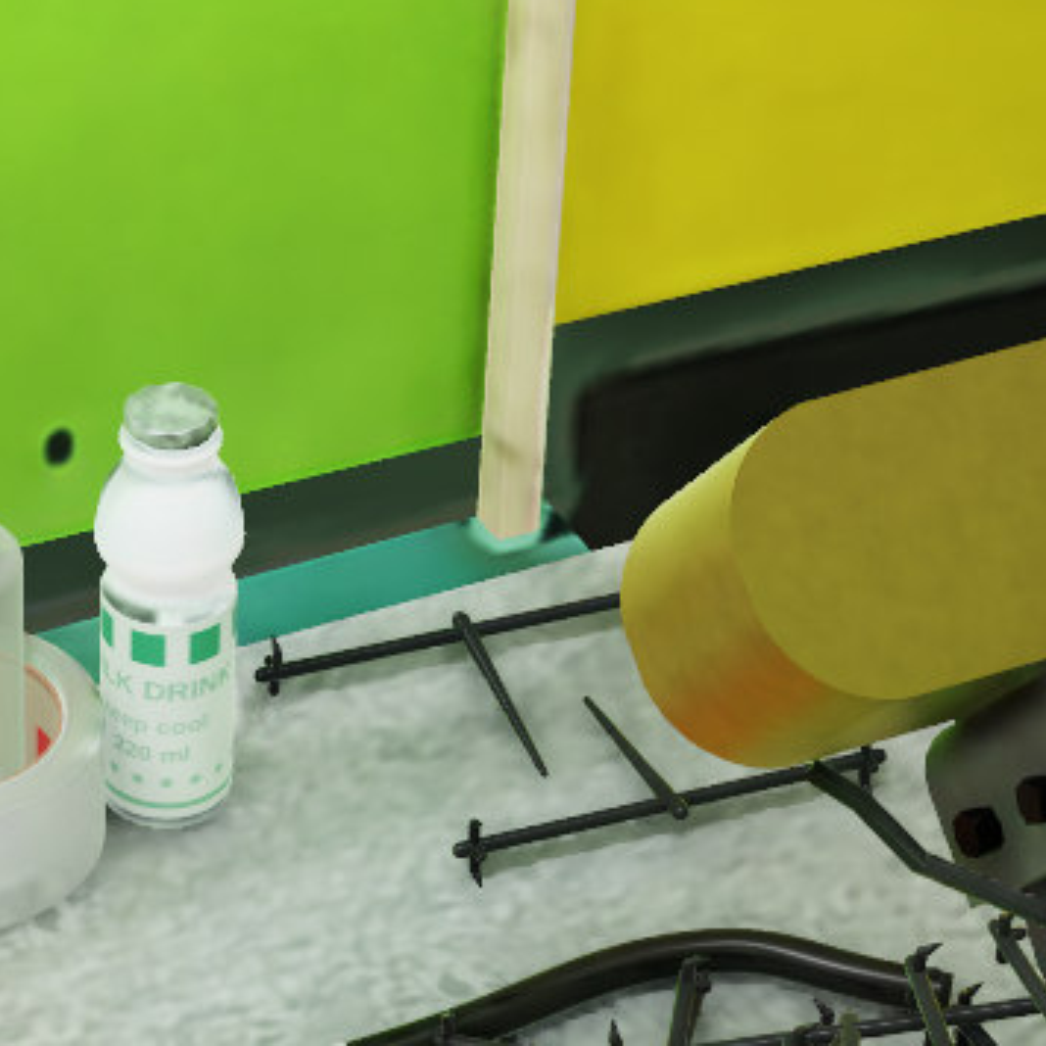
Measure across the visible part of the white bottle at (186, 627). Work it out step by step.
Actual size: about 4.4 cm
Edges: (100, 627), (235, 627)
Size in the image = 235 - 100 = 135 px
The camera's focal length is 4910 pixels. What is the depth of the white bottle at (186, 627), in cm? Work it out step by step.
Distance from the camera = focal length * actual size / size in the image = 4910 * 4.4 / 135 = 160.0 cm
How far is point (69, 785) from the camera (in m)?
1.578
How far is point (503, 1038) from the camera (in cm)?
155.4
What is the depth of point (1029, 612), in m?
0.662
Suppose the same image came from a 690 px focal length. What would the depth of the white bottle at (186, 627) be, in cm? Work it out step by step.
Distance from the camera = focal length * actual size / size in the image = 690 * 4.4 / 135 = 22.5 cm
